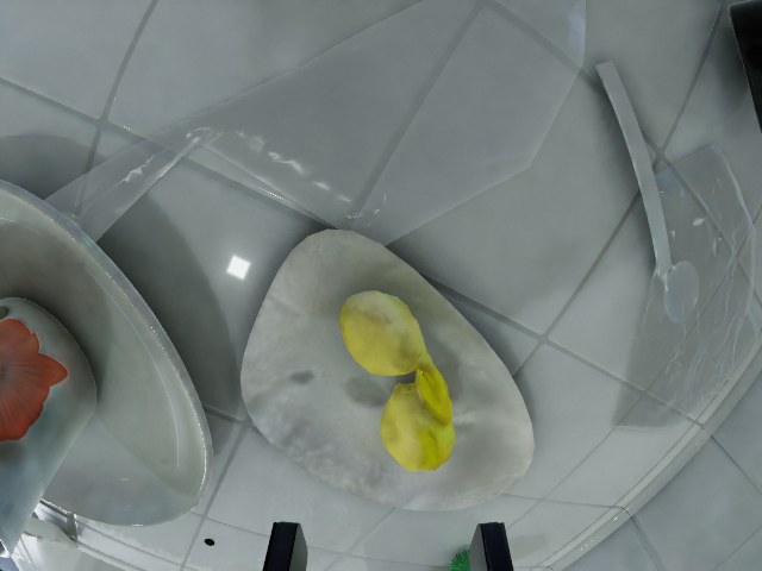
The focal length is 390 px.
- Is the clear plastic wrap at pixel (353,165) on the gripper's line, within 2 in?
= No.
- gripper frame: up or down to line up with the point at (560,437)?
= down
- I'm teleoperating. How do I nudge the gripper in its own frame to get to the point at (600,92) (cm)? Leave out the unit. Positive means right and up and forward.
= 9.3, 13.1, 9.4
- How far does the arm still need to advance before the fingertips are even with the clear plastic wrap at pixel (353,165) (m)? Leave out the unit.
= 0.076
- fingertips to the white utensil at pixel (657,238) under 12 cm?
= No.
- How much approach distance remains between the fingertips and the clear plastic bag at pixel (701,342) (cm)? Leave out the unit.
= 9.4
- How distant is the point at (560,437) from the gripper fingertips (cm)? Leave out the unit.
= 16.2
